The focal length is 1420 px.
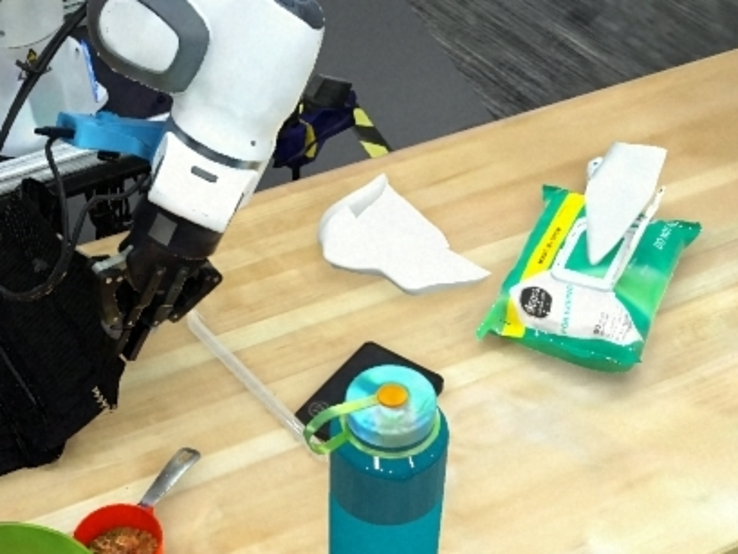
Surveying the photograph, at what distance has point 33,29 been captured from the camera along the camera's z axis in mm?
1520

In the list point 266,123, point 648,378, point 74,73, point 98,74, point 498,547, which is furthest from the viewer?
point 98,74

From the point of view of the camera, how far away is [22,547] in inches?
44.59

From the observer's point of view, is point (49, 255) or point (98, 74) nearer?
point (49, 255)

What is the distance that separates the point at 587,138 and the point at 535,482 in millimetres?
502

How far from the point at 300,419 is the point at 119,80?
624 millimetres

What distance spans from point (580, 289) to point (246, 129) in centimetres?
40.8

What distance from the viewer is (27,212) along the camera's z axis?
1.286m

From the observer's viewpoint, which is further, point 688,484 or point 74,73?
point 74,73

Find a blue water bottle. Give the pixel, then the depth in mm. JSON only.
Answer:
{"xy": [370, 553], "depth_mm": 1120}

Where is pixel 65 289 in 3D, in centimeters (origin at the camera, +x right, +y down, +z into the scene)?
(-26.7, 1.1, 126.2)

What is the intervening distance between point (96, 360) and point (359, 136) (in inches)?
75.72

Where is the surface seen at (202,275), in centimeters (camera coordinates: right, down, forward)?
(-14.2, -0.2, 122.1)

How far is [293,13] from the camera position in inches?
41.89

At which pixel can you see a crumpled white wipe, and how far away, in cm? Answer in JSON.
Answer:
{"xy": [372, 248], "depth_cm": 142.7}

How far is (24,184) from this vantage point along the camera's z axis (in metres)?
1.323

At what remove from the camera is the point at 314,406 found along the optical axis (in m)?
1.309

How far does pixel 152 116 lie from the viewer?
169.4 centimetres

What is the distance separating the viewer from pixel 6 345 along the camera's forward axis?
1306mm
